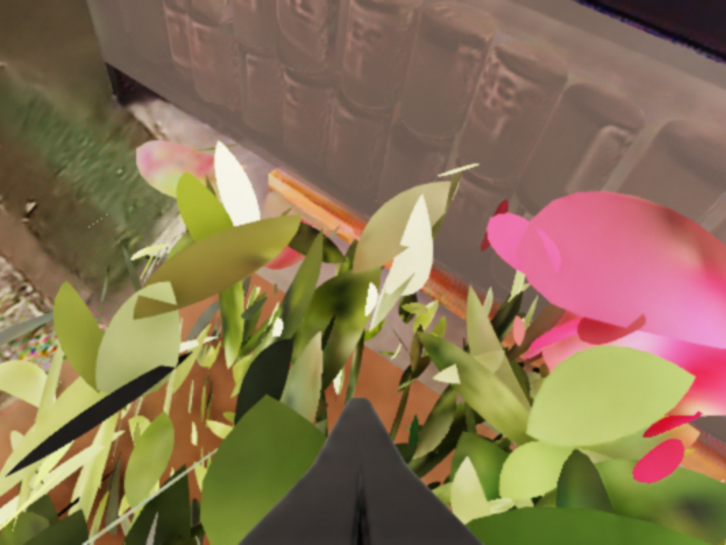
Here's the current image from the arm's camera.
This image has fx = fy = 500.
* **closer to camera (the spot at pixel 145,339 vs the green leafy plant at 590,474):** The green leafy plant at 590,474.
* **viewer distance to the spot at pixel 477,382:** 152 mm.
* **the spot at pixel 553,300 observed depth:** 124 mm.
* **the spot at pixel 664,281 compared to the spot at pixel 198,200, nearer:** The spot at pixel 664,281.
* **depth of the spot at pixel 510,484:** 141 mm.
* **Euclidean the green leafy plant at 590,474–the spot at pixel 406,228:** 85 mm.
